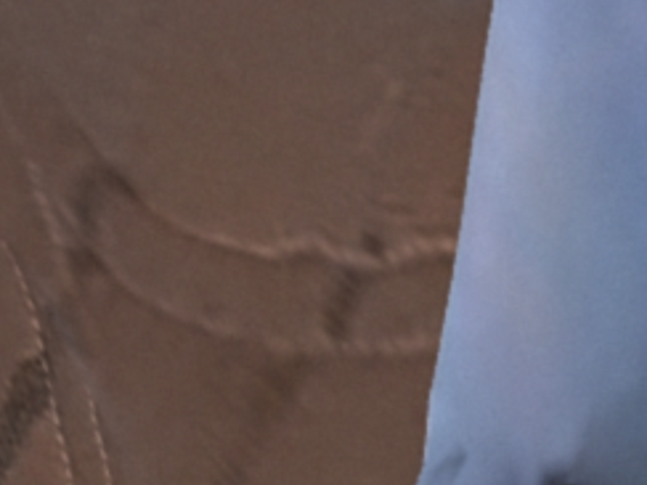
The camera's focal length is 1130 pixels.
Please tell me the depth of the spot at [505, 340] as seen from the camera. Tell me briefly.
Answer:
The depth is 6.3 centimetres.
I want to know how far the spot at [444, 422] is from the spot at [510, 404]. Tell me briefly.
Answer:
Around 0.4 centimetres, point to point.
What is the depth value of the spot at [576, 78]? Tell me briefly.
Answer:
Its depth is about 6.4 centimetres.
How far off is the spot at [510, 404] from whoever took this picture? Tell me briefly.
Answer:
Somewhere near 6.2 centimetres.
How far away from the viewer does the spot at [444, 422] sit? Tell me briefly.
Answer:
I'd estimate 6.3 centimetres.
